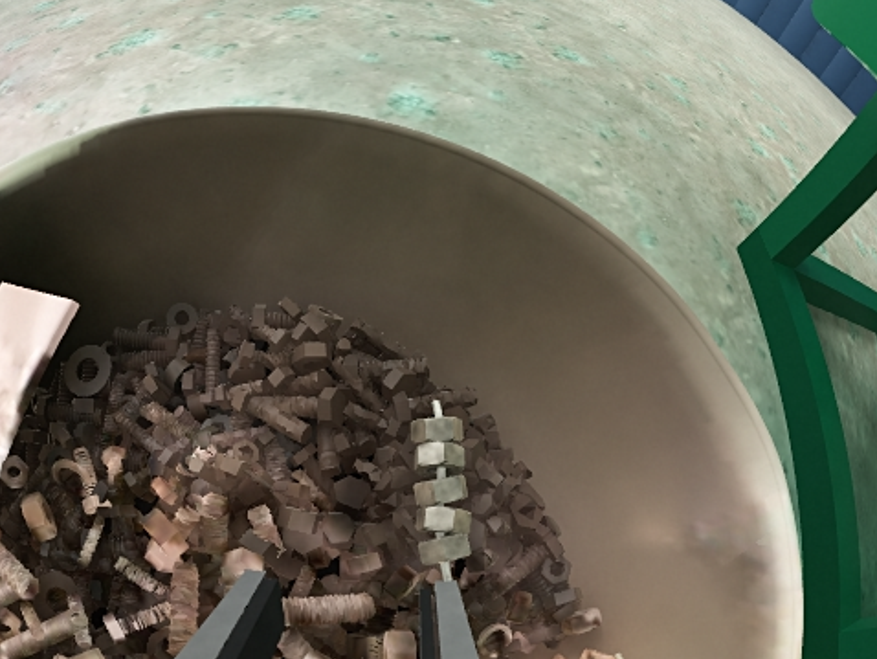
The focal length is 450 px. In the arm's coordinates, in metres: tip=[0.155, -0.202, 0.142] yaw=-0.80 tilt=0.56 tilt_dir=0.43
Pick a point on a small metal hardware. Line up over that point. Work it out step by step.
Small metal hardware: pixel (244, 527)
Spot straight below the gripper: (334, 582)
Offset right in the image: about -0.031 m
Offset up in the image: about 0.017 m
Image right, in the arm's axes = (cos(yaw), sin(yaw)) = (cos(-0.80), sin(-0.80)) = (0.697, -0.717)
Image up, in the arm's axes = (-sin(yaw), cos(yaw)) = (0.717, 0.697)
Move = offset right * image right + offset up * image up = -0.031 * (0.697, -0.717) + 0.017 * (0.717, 0.697) = (-0.009, 0.034) m
Target = tip + move = (0.155, -0.202) + (-0.009, 0.034) = (0.146, -0.168) m
Distance to move = sqrt((-0.009)^2 + 0.034^2) = 0.035 m
Lined up before the move (within 0.02 m)? 0.035 >= 0.02, so no
